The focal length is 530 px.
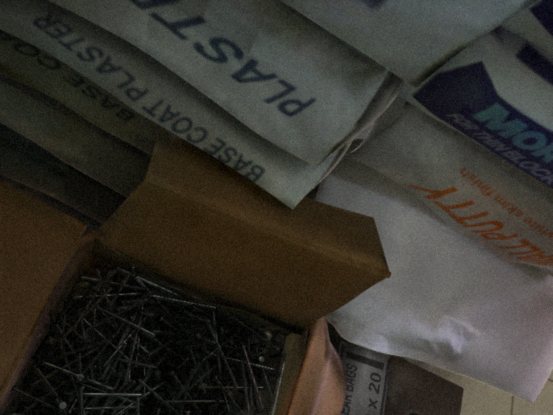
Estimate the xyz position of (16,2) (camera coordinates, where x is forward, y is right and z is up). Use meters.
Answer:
(0.370, -0.182, 0.143)

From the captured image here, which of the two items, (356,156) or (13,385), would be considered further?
(356,156)

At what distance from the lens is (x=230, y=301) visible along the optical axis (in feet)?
1.77

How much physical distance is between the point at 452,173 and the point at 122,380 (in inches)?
15.18

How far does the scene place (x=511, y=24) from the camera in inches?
13.17

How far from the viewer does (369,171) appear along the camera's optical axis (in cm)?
60.3

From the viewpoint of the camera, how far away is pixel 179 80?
0.38 m

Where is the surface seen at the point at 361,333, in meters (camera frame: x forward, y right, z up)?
(0.582, 0.094, -0.139)

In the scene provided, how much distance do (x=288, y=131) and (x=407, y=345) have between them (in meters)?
0.35

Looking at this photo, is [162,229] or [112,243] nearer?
[162,229]

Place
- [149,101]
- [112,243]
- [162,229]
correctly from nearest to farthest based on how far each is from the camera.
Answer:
[149,101]
[162,229]
[112,243]

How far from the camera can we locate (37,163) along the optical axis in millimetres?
584

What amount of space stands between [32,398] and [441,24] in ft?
1.51

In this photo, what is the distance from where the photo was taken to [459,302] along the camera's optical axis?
613 mm

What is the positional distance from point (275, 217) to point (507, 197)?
0.24 m

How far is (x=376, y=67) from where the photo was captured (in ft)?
1.03

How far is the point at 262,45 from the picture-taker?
30.2 centimetres

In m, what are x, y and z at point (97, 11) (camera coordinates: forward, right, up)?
(0.333, -0.113, 0.124)

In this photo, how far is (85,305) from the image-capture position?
1.758ft

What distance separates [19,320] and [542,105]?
45.8 centimetres

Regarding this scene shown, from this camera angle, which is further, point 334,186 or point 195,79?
point 334,186

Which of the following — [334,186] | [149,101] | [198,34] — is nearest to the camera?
[198,34]

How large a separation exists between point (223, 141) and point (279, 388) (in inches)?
11.17
